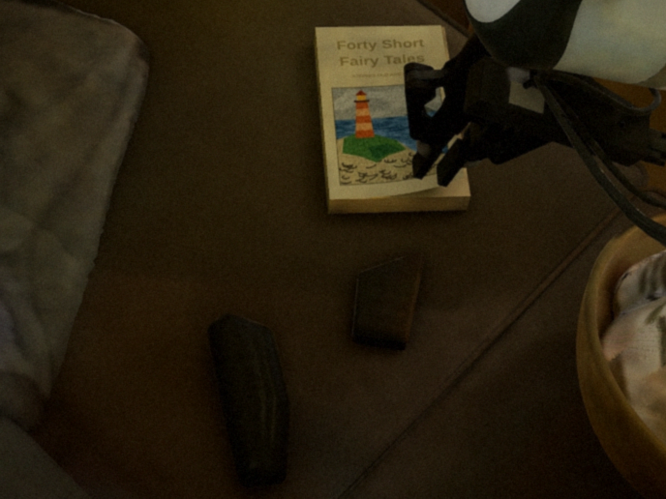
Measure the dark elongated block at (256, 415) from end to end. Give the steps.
Physical size: about 14.1 cm
Endpoints: (237, 315), (271, 486)
Size in pixels = sqrt((271 - 237)^2 + (486 - 315)^2) = 174 px
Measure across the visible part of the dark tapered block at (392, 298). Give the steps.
Physical size: about 5.1 cm
Endpoints: (356, 291), (415, 303)
Size in pixels = sqrt((415 - 356)^2 + (303 - 291)^2) = 60 px
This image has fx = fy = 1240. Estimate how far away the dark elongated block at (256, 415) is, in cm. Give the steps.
Distance = focal length * physical size / size in pixels = 1240 * 14.1 / 174 = 100.5 cm
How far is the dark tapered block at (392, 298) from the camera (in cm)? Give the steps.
Distance = focal length * physical size / size in pixels = 1240 * 5.1 / 60 = 105.4 cm
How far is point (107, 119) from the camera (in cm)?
111.0
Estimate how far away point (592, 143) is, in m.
0.824
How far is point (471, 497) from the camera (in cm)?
97.4
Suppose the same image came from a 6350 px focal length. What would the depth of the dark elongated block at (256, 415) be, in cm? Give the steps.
Distance = focal length * physical size / size in pixels = 6350 * 14.1 / 174 = 514.6 cm
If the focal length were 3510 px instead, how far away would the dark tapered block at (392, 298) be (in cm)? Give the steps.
Distance = focal length * physical size / size in pixels = 3510 * 5.1 / 60 = 298.4 cm
